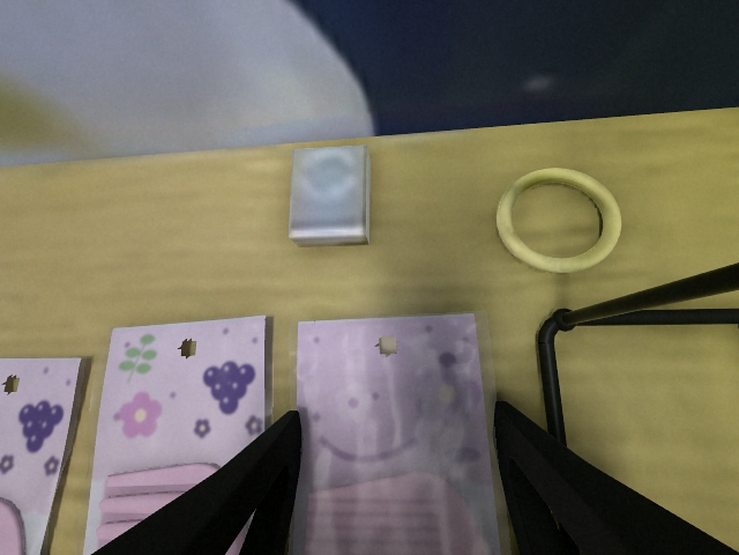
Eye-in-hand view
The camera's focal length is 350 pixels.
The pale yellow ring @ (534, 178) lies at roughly 12 cm from the camera.
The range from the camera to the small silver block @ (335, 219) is 12 cm.
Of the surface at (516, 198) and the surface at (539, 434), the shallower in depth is the surface at (539, 434).
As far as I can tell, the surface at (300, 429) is 11 cm from the camera.
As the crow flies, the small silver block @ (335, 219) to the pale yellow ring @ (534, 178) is 7 cm.
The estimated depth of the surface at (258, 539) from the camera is 9 cm.
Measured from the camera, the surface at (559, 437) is 10 cm away.
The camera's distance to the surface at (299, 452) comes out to 11 cm.
